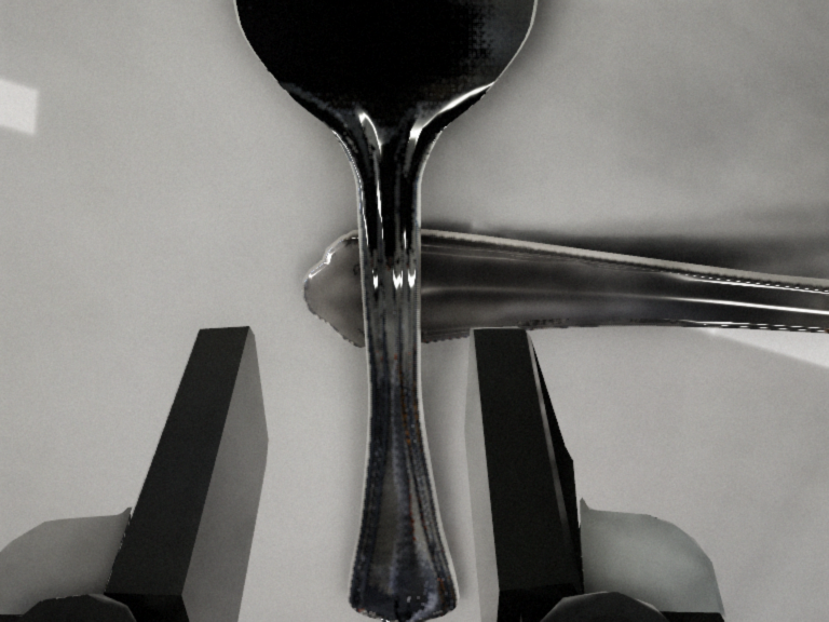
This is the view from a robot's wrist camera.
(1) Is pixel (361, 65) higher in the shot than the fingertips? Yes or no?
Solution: Yes
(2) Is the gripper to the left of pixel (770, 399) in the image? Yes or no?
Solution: Yes
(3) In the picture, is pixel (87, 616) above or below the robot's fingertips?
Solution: Below
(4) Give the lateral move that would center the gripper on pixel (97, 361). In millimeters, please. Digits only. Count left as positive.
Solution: +53
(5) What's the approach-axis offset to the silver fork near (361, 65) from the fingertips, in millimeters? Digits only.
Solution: 31
